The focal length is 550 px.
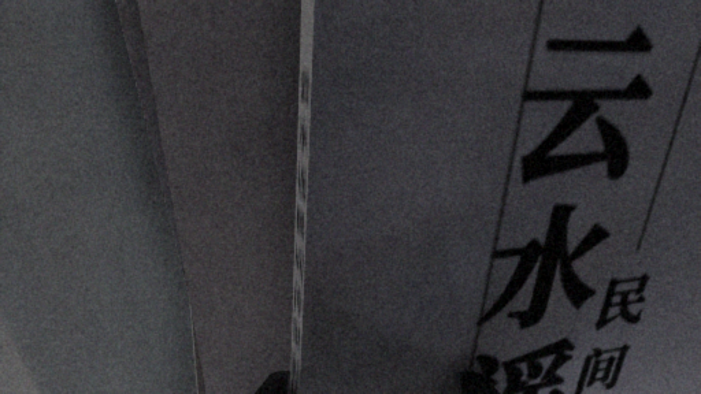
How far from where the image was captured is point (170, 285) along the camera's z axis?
15.2cm

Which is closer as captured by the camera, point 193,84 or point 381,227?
point 381,227

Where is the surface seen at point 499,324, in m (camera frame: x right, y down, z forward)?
(0.024, 0.021, 0.091)

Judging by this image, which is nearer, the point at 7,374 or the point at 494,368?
the point at 494,368

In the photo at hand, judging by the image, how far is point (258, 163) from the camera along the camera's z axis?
0.350 feet

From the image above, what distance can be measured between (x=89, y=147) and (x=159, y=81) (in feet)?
0.15

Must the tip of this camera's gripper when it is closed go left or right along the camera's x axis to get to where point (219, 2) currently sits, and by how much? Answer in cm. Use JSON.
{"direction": "left", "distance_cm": 2.6}

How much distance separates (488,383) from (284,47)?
6.7cm

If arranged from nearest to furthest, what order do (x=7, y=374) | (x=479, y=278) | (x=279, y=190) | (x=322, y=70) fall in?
(x=322, y=70) < (x=479, y=278) < (x=279, y=190) < (x=7, y=374)

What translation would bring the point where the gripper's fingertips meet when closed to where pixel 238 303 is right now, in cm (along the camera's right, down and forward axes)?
(-2.7, -1.4, 2.1)

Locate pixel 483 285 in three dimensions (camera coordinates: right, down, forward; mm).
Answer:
(21, 14, 86)

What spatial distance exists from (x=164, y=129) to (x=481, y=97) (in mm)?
57

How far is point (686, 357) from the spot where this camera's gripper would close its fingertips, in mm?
67

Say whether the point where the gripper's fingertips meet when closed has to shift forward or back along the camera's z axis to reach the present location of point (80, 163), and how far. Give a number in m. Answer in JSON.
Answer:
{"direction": "forward", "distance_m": 0.037}

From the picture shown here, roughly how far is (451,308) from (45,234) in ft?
0.34

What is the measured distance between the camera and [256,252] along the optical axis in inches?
4.47

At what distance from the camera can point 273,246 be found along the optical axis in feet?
0.37

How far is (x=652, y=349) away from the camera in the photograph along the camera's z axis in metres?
0.11

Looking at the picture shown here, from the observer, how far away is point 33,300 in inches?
5.57

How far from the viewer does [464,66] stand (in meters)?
0.07

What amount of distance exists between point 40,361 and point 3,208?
0.04 metres

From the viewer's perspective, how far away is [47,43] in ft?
0.40

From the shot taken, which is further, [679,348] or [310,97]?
[679,348]

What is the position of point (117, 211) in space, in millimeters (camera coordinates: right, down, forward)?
(-59, 4, 139)

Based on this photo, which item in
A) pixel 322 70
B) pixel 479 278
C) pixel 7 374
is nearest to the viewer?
pixel 322 70

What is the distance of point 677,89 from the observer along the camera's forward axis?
0.08 m

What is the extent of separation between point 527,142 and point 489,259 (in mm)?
19
